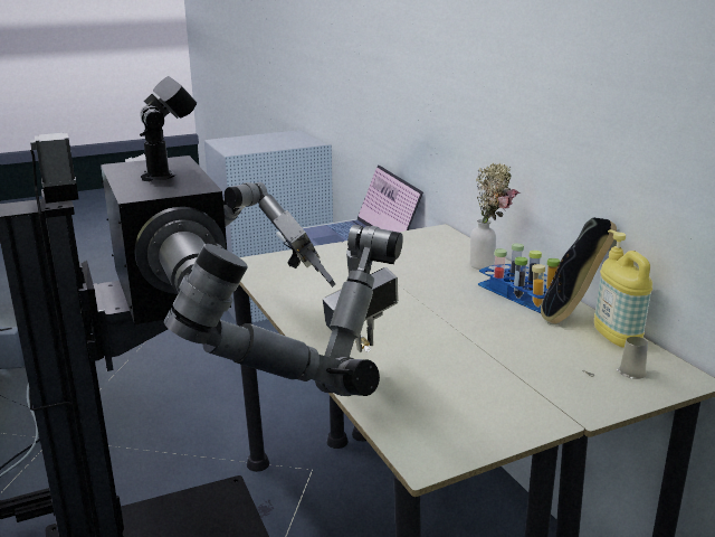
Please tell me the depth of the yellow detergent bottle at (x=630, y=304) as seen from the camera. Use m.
Maybe 1.75 m.

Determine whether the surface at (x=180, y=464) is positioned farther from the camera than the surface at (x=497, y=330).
Yep

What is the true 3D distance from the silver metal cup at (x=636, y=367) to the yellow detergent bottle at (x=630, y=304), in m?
roughly 0.16 m

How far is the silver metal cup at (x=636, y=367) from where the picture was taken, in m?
The depth is 1.67 m.

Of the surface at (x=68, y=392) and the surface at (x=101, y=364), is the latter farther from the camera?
Yep

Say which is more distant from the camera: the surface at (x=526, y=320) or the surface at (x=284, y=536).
Farther: the surface at (x=284, y=536)

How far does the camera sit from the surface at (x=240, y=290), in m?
Roughly 2.32 m from the viewpoint.

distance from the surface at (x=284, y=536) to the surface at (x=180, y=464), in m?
Roughly 0.53 m.

